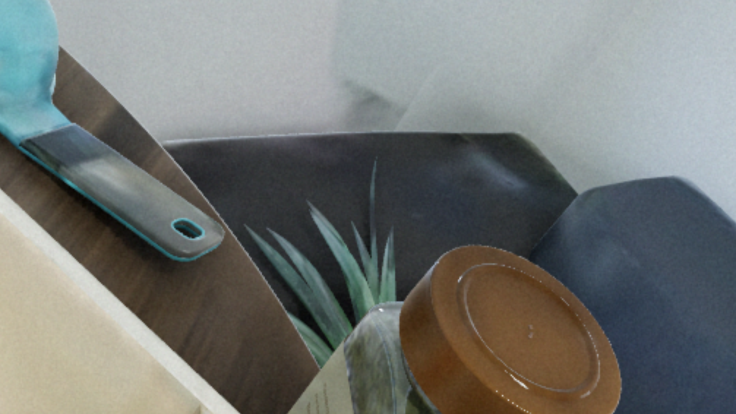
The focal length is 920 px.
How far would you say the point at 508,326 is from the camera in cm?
17.4

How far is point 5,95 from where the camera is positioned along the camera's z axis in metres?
0.295

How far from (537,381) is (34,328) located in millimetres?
110

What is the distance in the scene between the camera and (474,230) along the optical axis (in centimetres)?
125.7

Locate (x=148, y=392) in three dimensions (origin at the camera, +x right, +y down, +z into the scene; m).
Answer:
(-0.045, 0.038, 0.190)

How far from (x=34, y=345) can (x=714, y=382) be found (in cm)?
101.5

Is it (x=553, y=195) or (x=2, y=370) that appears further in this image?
(x=553, y=195)

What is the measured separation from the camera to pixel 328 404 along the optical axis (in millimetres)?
197

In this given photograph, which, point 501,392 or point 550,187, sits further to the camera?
point 550,187

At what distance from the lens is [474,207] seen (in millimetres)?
1296

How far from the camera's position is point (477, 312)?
0.172 meters

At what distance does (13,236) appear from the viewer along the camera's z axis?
194mm

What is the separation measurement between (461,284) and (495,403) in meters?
0.025

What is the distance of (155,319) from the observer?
27.5 cm

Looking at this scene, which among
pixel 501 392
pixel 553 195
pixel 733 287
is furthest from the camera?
pixel 553 195

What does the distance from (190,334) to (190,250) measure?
2.6 cm

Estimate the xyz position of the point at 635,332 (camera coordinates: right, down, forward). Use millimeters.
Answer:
(335, 157, 1150)
